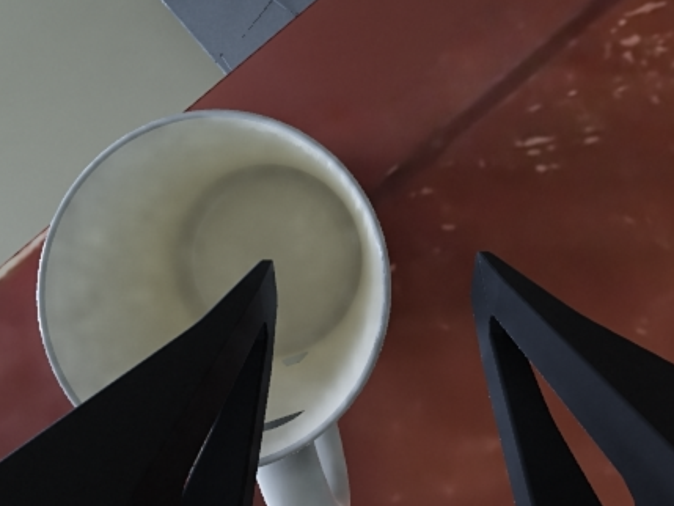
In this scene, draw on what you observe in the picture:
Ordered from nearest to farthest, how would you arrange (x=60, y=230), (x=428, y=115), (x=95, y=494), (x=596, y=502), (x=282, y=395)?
1. (x=95, y=494)
2. (x=596, y=502)
3. (x=60, y=230)
4. (x=282, y=395)
5. (x=428, y=115)

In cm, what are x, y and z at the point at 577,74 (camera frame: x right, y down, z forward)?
(10.8, -8.2, 20.4)

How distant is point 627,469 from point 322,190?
15.7cm

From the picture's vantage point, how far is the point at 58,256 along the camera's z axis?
126 mm

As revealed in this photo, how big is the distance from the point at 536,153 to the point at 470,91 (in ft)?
0.131

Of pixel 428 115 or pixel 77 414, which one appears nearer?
pixel 77 414

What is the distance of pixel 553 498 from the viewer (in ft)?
0.299

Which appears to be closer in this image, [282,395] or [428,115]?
[282,395]

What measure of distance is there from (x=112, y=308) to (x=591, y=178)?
7.82 inches

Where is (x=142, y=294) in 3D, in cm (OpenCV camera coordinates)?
(-7.1, 1.3, 17.5)

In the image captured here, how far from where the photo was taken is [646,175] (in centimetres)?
20.7

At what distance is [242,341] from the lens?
0.088 metres

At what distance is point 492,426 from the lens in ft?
0.712

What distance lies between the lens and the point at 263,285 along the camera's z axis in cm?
10.2

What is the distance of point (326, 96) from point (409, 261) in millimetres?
84

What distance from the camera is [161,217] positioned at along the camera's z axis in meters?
0.181

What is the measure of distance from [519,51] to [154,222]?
174 millimetres

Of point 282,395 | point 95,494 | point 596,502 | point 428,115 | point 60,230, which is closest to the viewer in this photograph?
point 95,494

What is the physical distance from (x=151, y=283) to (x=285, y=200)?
63 mm

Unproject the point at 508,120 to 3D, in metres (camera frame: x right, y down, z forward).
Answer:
(0.077, -0.061, 0.206)

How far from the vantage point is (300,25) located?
8.06 inches

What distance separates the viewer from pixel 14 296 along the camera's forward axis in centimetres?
21.8

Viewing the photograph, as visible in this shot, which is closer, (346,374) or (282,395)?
(346,374)
